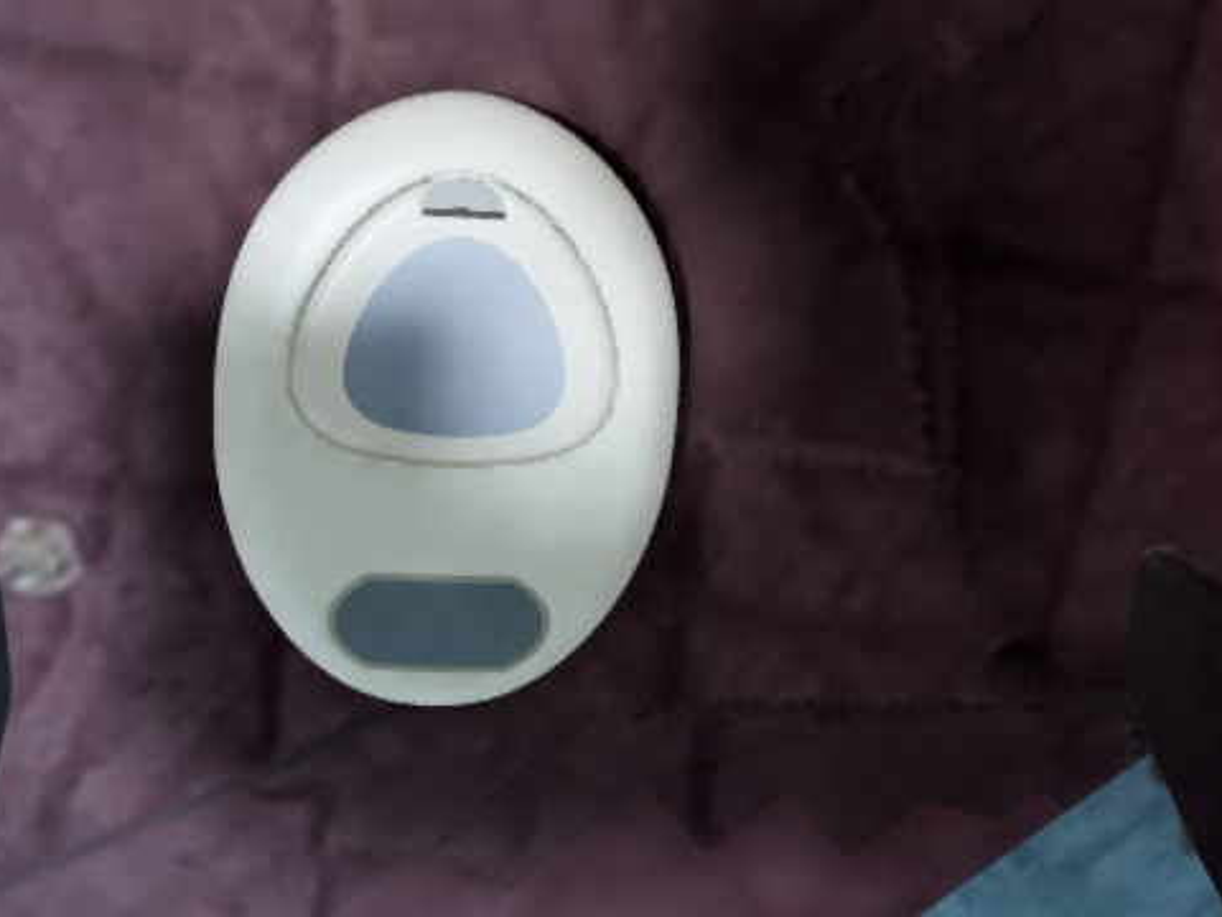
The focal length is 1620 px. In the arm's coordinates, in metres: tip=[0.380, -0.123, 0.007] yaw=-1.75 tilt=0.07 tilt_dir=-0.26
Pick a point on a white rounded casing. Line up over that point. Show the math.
White rounded casing: pixel (416, 301)
Spot straight below the gripper: (513, 353)
Offset right in the image ≈ -0.011 m
Offset up in the image ≈ 0.006 m
Image right, in the arm's axes = (cos(yaw), sin(yaw)) = (cos(-1.75), sin(-1.75)) = (-0.178, -0.984)
Image up, in the arm's axes = (-sin(yaw), cos(yaw)) = (0.984, -0.178)
Move = offset right * image right + offset up * image up = -0.011 * (-0.178, -0.984) + 0.006 * (0.984, -0.178) = (0.008, 0.010) m
Goal = tip + move = (0.380, -0.123) + (0.008, 0.010) = (0.388, -0.113) m
Length of the move = sqrt(0.008^2 + 0.010^2) = 0.013 m
Lined up before moving (within 0.02 m)? 0.013 < 0.02, so yes
